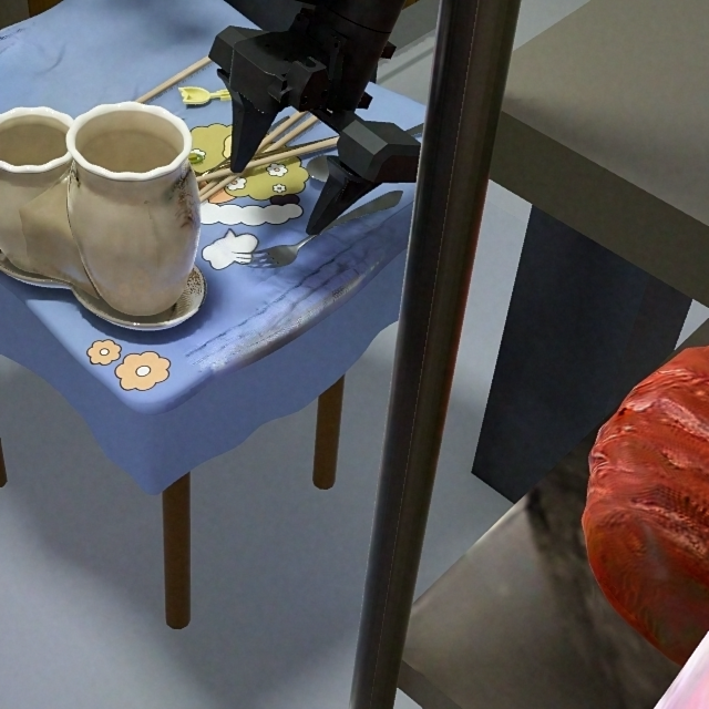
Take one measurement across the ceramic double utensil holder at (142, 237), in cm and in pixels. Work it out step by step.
Actual size ≈ 14.3 cm
Edges: (100, 105), (100, 294)
Size in the image = 294 − 105 = 189 px
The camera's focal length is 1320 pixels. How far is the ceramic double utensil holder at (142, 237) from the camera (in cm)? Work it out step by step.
Depth = focal length × actual size / size in the image = 1320 × 14.3 / 189 = 99.9 cm
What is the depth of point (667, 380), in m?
0.991
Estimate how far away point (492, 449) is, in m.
1.562
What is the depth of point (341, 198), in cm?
96.3
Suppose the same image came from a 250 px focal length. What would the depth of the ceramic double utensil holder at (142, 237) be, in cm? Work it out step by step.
Depth = focal length × actual size / size in the image = 250 × 14.3 / 189 = 18.9 cm
